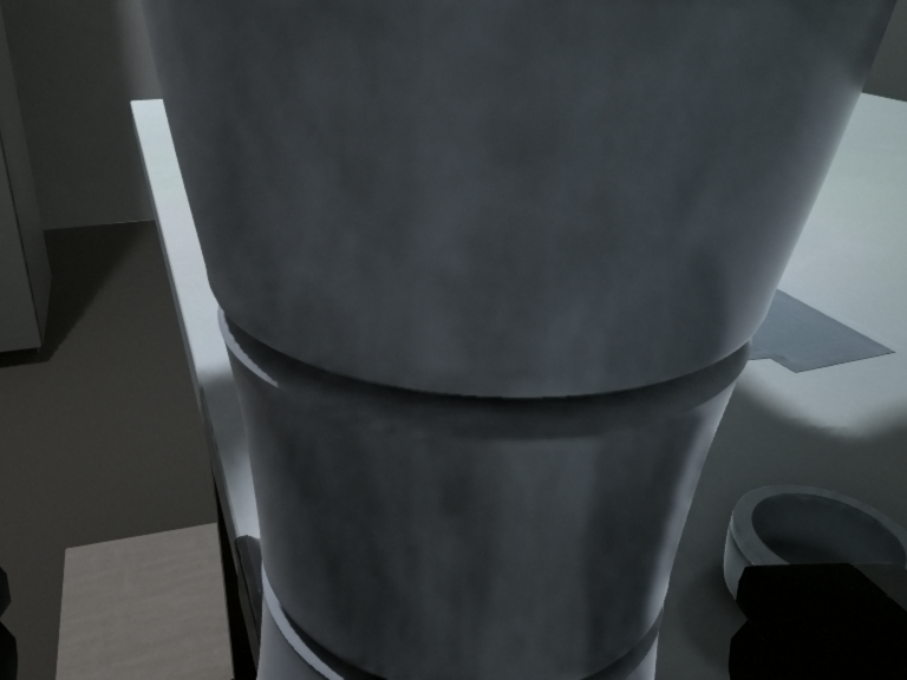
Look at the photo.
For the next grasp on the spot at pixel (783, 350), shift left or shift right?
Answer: right
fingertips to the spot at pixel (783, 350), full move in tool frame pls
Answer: right by 16.2 cm / down by 3.1 cm / forward by 22.3 cm
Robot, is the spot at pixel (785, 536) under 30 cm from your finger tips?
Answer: yep
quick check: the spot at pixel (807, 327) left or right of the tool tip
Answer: right
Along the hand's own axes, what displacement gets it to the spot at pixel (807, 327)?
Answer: right by 18.1 cm / down by 2.7 cm / forward by 24.2 cm
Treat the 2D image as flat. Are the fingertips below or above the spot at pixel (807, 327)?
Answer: below
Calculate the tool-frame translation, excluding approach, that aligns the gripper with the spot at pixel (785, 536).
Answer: right by 11.0 cm / down by 5.2 cm
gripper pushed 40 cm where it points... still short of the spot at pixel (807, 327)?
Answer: nope
